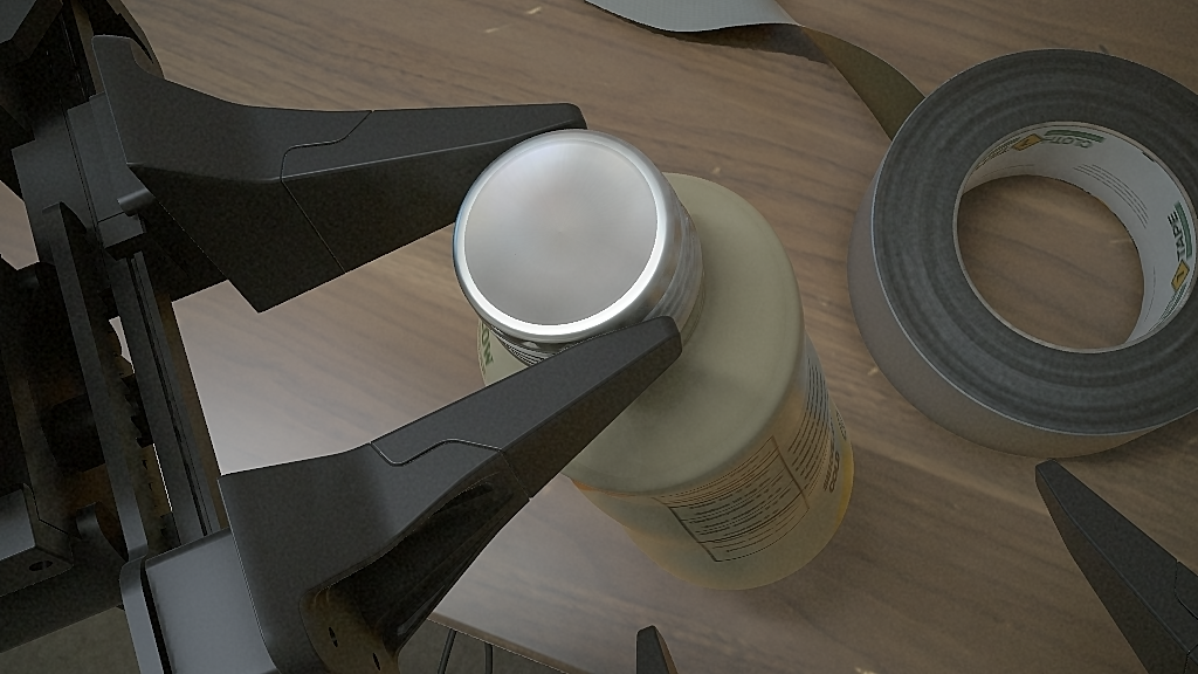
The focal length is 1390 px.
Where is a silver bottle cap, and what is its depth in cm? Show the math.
Location: (570, 219)
Edges: (455, 268), (689, 213)
Size in pixels = sqrt((689 - 455)**2 + (268 - 213)**2) = 240 px
Actual size ~ 3.9 cm
Depth = focal length * actual size / size in pixels = 1390 * 3.9 / 240 = 22.6 cm
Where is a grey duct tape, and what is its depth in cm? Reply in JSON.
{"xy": [907, 327], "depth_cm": 44.9}
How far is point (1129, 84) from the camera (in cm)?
46.8
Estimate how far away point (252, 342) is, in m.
0.500
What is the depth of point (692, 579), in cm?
36.5
